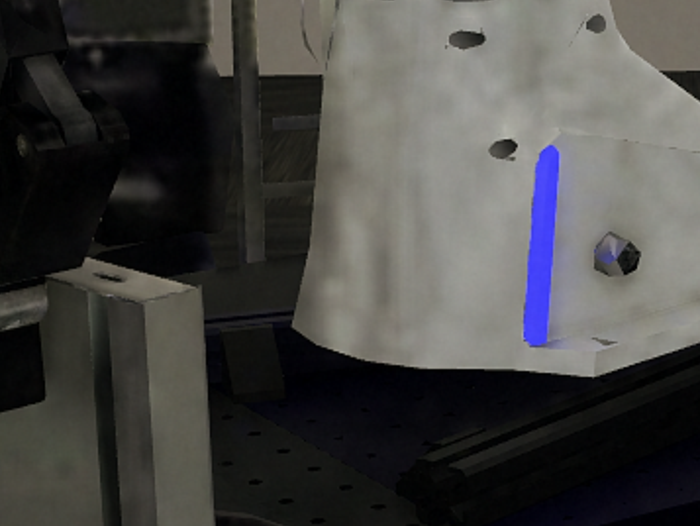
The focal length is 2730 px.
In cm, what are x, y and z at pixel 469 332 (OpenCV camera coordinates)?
(4.5, 2.6, 103.4)

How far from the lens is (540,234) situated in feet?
3.352

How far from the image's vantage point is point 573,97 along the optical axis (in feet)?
3.402

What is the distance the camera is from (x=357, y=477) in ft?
3.428

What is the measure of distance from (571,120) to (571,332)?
3.19 inches

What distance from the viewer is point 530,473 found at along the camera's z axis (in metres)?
1.012

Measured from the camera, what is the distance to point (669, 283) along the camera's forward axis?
1.077m

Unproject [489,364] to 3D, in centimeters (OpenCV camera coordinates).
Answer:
(5.3, 3.8, 103.4)

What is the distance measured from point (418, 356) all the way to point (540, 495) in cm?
7.4

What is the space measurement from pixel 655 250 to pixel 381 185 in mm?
114

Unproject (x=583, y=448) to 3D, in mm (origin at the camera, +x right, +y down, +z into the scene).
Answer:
(88, 70, 1033)

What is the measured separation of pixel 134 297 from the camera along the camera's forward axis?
73.9cm

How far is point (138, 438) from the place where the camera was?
743 millimetres

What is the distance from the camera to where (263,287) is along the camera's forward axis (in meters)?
1.353

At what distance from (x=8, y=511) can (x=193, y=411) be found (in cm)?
11.3

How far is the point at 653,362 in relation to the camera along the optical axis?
1.169m

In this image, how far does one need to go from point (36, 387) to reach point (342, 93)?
1.025 ft
